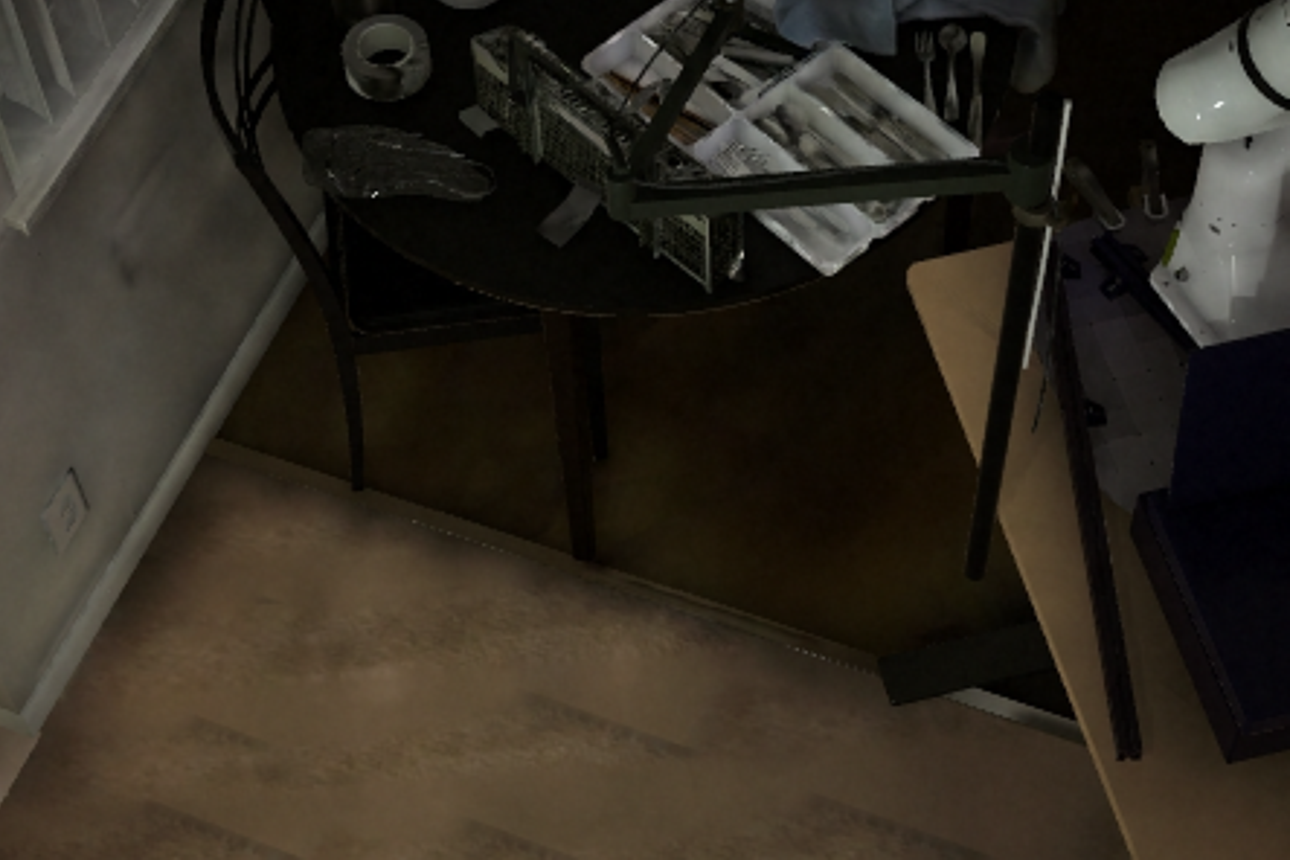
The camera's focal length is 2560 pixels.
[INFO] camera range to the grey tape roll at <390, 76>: 3.6 metres
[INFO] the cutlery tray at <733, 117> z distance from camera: 3.5 metres
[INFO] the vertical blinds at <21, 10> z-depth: 3.4 metres
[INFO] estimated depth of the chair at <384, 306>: 3.7 metres
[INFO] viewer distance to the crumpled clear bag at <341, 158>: 3.5 metres
